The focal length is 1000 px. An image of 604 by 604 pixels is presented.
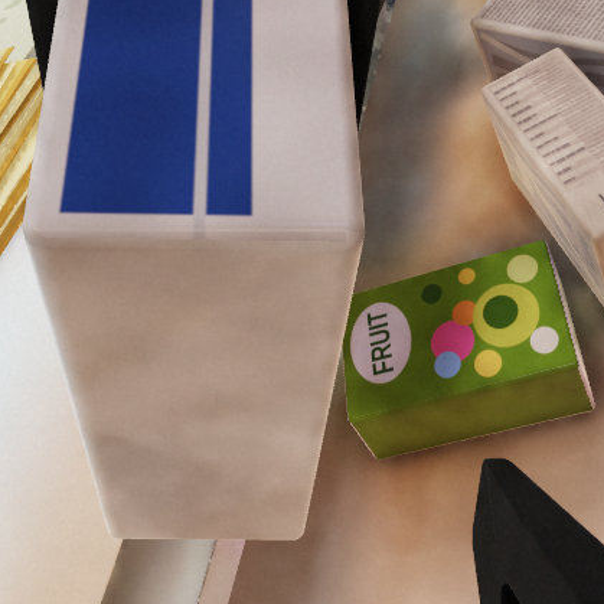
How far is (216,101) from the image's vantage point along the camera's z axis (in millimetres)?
121

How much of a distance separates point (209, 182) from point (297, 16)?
3.0cm

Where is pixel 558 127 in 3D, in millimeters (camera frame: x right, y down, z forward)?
(104, -71, 408)

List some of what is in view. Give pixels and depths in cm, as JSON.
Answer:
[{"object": "white carton", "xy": [160, 143], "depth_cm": 11.6}, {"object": "green carton", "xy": [521, 352], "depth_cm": 38.6}]

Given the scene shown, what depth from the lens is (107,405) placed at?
0.146 meters

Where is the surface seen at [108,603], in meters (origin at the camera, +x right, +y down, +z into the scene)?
(-0.056, 0.087, 0.291)

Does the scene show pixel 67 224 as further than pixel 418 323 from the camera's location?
No

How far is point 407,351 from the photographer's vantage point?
40.7 cm

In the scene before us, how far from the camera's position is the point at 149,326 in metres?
0.126

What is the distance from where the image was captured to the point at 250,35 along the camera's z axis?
0.416 ft

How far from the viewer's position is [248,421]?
15.1 centimetres

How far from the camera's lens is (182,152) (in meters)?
0.116

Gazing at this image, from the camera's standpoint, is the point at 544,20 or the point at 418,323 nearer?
the point at 418,323

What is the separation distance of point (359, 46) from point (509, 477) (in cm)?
6.4

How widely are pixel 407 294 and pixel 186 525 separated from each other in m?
0.247

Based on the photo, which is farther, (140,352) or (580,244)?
(580,244)

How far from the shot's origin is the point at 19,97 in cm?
43.5
